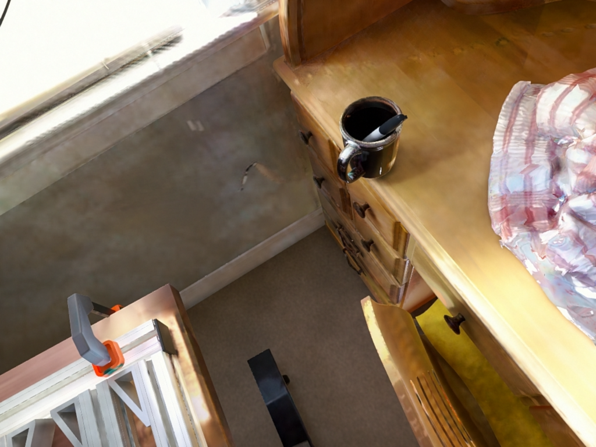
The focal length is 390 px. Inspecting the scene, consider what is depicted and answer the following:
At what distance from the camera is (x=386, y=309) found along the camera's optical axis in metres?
0.476

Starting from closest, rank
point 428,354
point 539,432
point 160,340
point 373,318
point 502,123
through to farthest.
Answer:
point 373,318
point 160,340
point 502,123
point 539,432
point 428,354

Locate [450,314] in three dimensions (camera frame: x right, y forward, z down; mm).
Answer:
(264, 677, 158)

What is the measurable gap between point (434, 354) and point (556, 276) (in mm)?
344

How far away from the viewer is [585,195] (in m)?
0.418

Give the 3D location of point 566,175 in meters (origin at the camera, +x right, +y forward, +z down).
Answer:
(0.304, 0.443, -0.054)

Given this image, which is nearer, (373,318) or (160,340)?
(373,318)

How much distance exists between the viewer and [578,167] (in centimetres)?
41.6

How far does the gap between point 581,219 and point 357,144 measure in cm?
25.4

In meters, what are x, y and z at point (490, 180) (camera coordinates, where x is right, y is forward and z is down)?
(0.241, 0.489, -0.054)

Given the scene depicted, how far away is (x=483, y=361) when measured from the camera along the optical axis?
63.0 cm

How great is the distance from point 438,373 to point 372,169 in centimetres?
40.7

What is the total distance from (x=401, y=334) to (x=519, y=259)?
0.163 meters

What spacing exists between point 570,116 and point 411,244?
246 mm

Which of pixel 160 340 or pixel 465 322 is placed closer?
pixel 160 340

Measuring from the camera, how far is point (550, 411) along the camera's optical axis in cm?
45.1

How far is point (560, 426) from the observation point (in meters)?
0.439

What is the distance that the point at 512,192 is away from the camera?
0.469 metres

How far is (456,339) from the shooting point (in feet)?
2.143

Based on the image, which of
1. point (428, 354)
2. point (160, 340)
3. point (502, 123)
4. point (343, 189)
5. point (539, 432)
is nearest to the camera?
point (160, 340)

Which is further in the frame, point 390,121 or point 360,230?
point 360,230

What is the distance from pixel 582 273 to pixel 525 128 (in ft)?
0.618

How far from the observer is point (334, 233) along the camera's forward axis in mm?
1149
